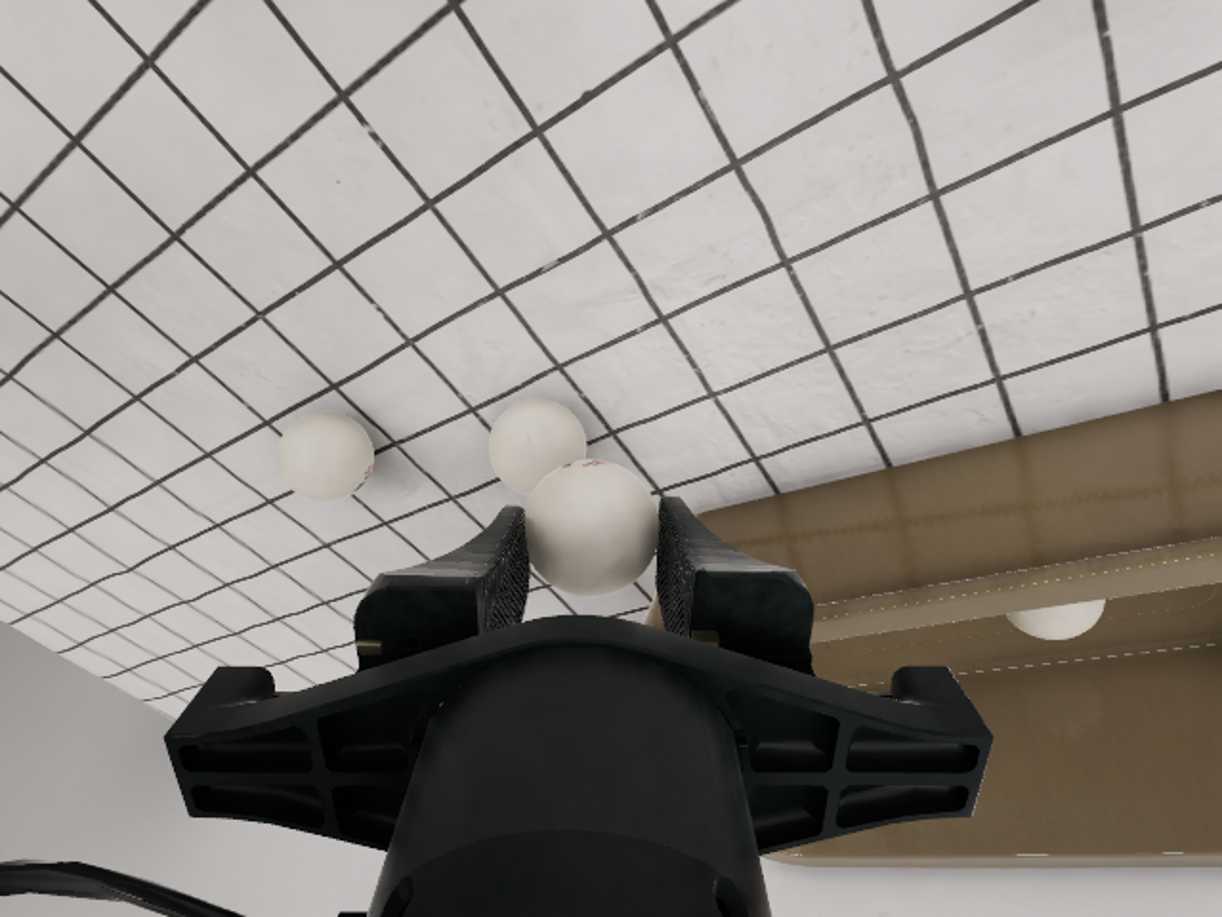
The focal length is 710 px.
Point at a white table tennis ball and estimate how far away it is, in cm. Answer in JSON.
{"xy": [323, 463], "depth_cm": 29.1}
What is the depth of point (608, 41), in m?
0.199
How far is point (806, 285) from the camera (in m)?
0.243
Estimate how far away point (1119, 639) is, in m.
0.348
